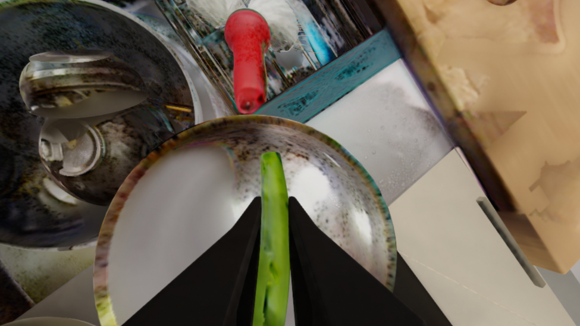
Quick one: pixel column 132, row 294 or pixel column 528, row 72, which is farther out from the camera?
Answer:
pixel column 528, row 72
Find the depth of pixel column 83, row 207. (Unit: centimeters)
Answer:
approximately 31.5 centimetres
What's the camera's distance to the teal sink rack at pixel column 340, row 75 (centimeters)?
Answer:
approximately 19.6 centimetres
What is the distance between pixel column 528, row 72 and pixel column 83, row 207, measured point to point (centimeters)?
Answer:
approximately 57.4 centimetres
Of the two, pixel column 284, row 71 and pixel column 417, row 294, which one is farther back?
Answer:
pixel column 417, row 294
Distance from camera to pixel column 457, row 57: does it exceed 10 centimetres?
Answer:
yes
